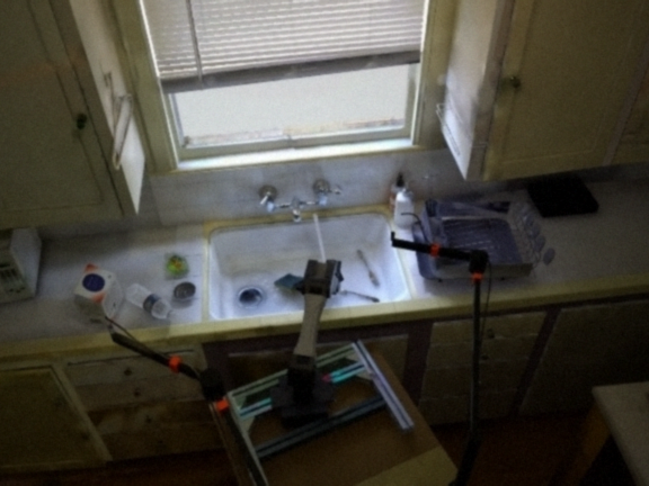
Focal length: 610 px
Operator: Looking at this photo, what's the depth of the drawer at (x=139, y=449)?
Robot: About 2.5 meters.
Operator: In this image, which is closer: the surface at (x=510, y=240) or the cabinet door at (x=568, y=117)?
Robot: The cabinet door at (x=568, y=117).
Operator: Please tell me the depth of the dish rack at (x=498, y=231) as seen from the camera.
Robot: About 2.3 meters.
Operator: depth of the surface at (x=130, y=235)
Robot: About 2.4 meters.
Operator: depth of the surface at (x=104, y=417) relative to the surface at (x=323, y=386), how much more
Robot: About 0.4 meters.
Operator: Could you tell me how far apart the drawer at (x=139, y=449) and the surface at (x=232, y=398) really are?
Robot: About 0.9 meters.
Operator: i need the depth for the surface at (x=130, y=402)
Robot: About 2.3 meters.
